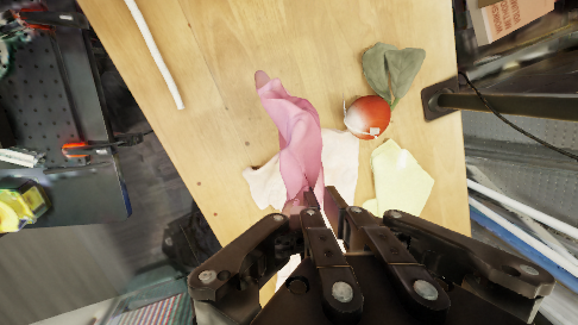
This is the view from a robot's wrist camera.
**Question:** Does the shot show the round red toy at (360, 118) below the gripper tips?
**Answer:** No.

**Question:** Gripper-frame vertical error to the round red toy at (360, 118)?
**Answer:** You need 3.7 cm up.

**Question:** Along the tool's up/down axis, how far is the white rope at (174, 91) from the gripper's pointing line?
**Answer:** Nudge it 8.2 cm up.

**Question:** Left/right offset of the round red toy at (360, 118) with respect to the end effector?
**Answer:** About 12.0 cm to the right.

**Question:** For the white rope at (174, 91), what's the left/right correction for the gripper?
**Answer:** 20.4 cm to the left or so.

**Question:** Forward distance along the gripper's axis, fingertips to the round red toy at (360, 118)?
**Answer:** Roughly 24.0 cm ahead of the tips.

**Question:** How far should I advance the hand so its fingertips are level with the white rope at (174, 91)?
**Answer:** Close to 25.7 cm.

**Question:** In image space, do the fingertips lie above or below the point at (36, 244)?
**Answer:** In the camera image, the fingertips are above the point at (36, 244).

